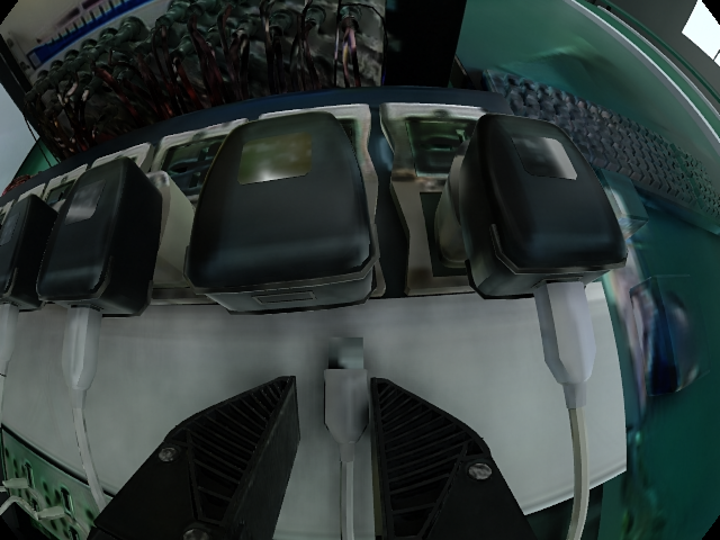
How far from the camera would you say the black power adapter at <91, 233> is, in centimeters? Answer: About 6.2 centimetres from the camera.
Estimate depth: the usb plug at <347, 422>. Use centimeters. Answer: It's about 8.6 centimetres away.
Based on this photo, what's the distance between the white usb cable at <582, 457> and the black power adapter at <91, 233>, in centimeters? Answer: That's roughly 14.3 centimetres.
